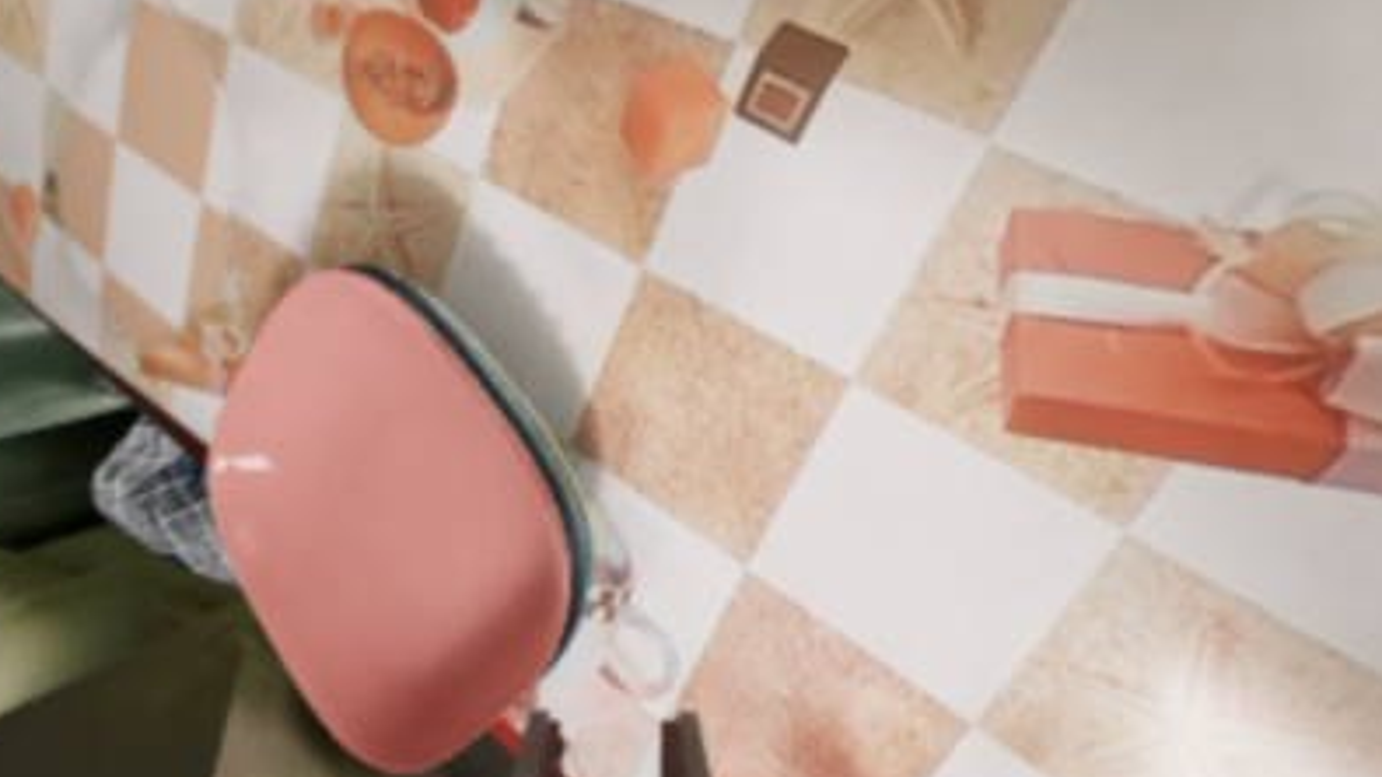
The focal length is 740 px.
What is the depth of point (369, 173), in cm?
26.4
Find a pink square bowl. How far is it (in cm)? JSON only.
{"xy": [330, 435], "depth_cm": 27.5}
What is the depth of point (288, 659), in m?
0.265
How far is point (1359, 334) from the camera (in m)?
0.141
